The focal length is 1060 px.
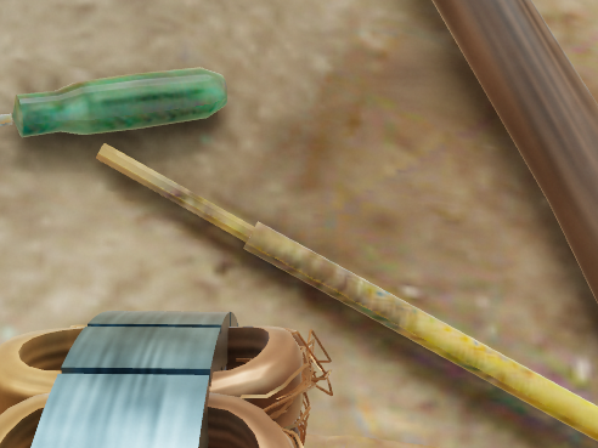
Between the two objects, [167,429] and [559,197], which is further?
[559,197]

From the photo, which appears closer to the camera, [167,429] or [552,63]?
[167,429]

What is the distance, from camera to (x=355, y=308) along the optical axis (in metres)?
0.400

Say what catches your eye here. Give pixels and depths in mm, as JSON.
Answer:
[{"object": "small green screwdriver", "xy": [164, 103], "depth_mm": 393}, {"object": "stator", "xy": [165, 436], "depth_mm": 142}]

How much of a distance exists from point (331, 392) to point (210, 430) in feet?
0.188

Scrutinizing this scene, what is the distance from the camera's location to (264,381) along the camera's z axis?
15.9 cm

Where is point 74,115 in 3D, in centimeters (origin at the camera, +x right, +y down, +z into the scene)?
(-8.1, -3.9, 38.1)

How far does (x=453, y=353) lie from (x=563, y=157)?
95 millimetres

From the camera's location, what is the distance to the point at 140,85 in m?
0.390

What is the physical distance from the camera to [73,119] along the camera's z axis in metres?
0.382

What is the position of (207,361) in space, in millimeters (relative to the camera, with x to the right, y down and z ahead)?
(-14, 20, 158)

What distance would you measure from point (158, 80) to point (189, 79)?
0.012m

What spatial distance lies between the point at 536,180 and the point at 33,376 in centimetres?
31.9

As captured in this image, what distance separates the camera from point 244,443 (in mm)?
151

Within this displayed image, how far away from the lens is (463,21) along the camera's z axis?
44.7cm

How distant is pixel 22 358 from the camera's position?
17.3 centimetres

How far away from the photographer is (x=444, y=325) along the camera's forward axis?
39.9cm
